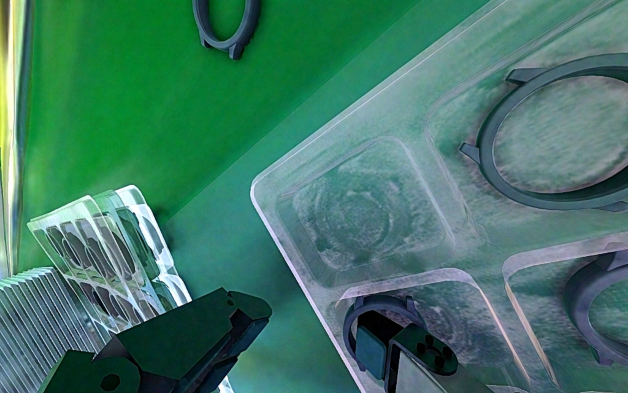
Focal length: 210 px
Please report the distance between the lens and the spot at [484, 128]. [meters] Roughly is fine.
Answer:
0.08 m.
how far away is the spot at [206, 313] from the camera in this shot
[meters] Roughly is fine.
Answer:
0.09 m.
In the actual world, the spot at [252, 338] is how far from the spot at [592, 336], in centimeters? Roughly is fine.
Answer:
15 cm.
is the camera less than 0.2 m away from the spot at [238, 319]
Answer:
Yes.
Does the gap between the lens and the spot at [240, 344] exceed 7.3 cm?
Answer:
Yes.
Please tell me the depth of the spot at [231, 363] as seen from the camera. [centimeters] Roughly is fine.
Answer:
12 cm.
